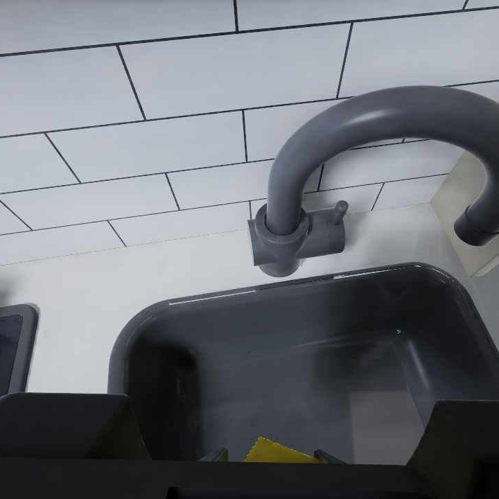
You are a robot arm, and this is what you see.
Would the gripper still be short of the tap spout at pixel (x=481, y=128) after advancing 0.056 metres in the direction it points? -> No
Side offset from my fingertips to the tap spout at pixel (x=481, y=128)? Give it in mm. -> I'd say 78 millimetres right.
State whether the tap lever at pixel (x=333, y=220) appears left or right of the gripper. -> Hmm, right.
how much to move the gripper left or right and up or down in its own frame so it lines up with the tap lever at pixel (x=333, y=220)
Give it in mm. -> Move 41 millimetres right and 80 millimetres up.
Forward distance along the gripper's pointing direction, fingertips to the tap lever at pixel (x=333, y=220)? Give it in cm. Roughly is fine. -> Something like 10 centimetres.
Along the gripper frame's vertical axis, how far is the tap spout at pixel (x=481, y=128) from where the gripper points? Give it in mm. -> It's 133 millimetres up in the gripper's frame.
